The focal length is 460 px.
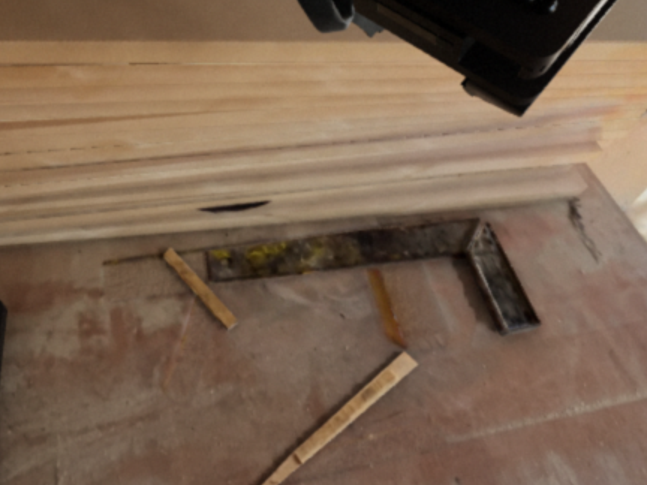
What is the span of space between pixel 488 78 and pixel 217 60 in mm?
210

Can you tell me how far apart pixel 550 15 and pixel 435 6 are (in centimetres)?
2.9

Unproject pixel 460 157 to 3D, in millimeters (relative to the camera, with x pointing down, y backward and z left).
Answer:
(-91, -516, -143)

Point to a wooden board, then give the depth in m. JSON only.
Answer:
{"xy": [415, 198], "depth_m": 0.523}

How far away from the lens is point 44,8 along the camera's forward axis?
0.903 ft

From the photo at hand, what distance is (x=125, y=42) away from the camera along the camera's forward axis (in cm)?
27.6

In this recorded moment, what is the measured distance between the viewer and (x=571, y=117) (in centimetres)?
51.2

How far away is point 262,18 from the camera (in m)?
0.31

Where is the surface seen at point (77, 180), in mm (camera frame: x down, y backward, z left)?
(-55, -382, 216)

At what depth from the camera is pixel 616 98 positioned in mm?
478

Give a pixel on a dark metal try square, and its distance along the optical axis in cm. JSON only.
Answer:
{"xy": [279, 262], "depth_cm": 46.3}

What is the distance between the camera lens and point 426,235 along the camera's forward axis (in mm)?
516

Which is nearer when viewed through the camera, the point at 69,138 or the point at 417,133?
the point at 69,138

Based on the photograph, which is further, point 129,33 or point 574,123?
point 574,123

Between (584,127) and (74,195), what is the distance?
0.53 meters

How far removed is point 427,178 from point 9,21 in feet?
1.32

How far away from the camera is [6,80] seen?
10.86 inches

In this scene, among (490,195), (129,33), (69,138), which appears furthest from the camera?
(490,195)

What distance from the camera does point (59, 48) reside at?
0.881ft
